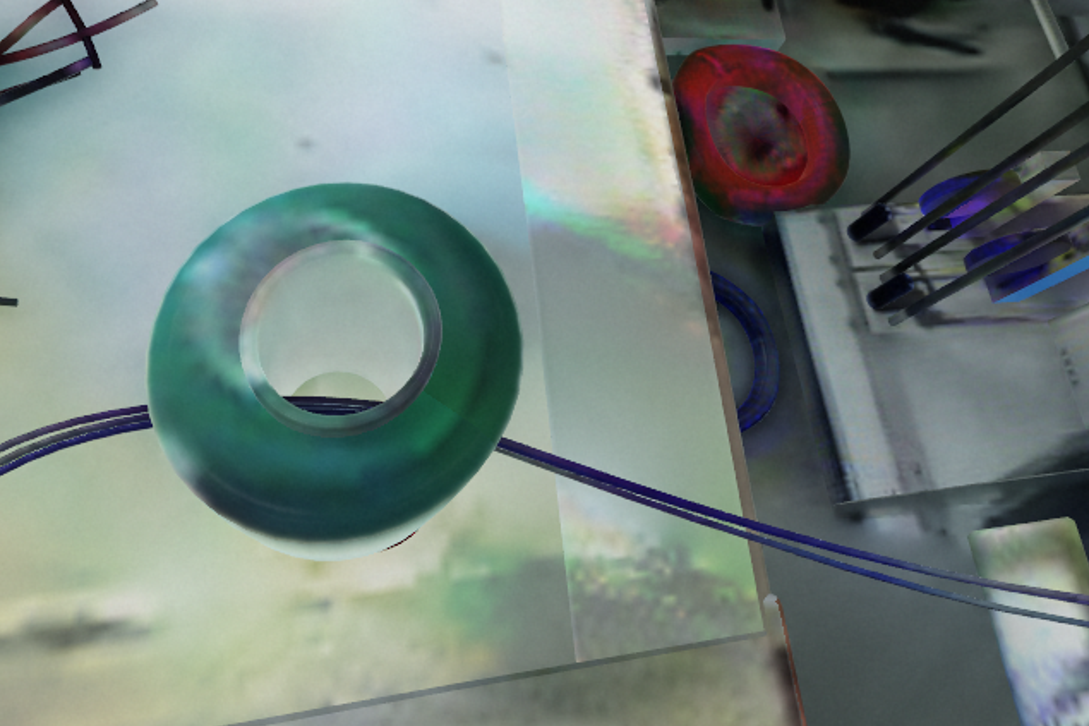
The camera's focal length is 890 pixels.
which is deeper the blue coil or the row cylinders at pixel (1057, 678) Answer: The blue coil.
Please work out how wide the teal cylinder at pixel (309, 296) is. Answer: 52 mm.
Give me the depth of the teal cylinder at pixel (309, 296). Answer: 135 mm.
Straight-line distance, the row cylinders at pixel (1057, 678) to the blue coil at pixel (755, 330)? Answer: 1015 mm.
